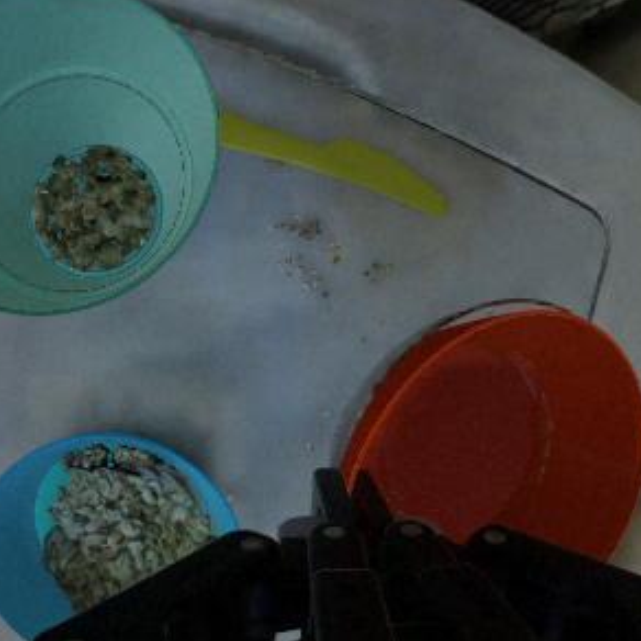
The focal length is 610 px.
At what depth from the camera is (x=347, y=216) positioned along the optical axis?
0.988 feet

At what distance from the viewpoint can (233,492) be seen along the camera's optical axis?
0.294 m

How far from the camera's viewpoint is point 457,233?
32.0cm

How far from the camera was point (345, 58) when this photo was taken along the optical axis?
0.309 metres

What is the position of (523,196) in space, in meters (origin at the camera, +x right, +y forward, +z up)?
(0.117, 0.333, 0.071)

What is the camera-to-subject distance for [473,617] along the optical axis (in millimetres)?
90

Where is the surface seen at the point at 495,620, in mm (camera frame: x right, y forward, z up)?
(30, 89, -49)

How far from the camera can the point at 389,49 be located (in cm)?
30.7

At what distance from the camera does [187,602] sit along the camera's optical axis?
0.097 meters

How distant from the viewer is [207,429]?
28.7 cm

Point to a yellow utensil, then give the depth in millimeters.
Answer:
(297, 152), 285 millimeters

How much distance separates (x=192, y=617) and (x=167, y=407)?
0.626 ft
